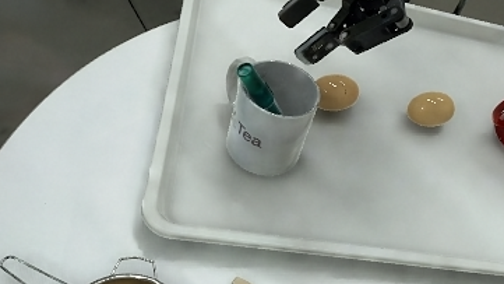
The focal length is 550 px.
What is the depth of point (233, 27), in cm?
73.6
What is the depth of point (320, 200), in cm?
60.2
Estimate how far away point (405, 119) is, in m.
0.722
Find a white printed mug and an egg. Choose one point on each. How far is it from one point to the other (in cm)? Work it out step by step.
White printed mug: at (263, 140), depth ≈ 55.5 cm
Egg: at (419, 111), depth ≈ 69.3 cm
Difference in the image plane ≈ 18.5 cm
Depth difference = 69.3 - 55.5 = 13.8 cm
Distance = √(difference in the image plane² + depth difference²) = √(18.5² + 13.8²) = 23.1 cm
